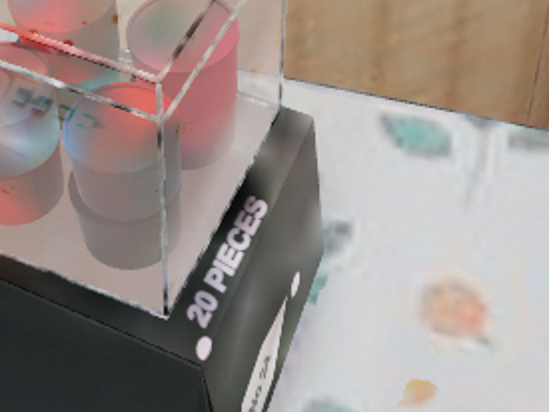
> Along the viewing direction, how far away is pixel (380, 379)? Give it in mm. Tell me briefly.
Pixel (380, 379) is at a depth of 529 mm.
> how far past pixel (288, 323) is pixel (520, 105), depth-wise
Give it in mm. Tell me briefly.
The extra depth of pixel (520, 105) over pixel (288, 323) is 698 mm.
> what depth is pixel (114, 299) at
Give it in mm. Tell me briefly.
Pixel (114, 299) has a depth from the camera of 461 mm.
> Roughly how far is pixel (380, 379) from pixel (316, 367) in the actual scene? Give it in mm. Tell me briefly.
distance from pixel (380, 379) to pixel (316, 367) is roughly 23 mm
> is pixel (352, 409) nearer to camera compared to pixel (306, 13)
Answer yes or no.
yes
> Along the viewing direction, how far away is pixel (316, 367)? Give it in mm. Answer in a sentence.
The distance from the camera to pixel (316, 367) comes out to 533 mm.
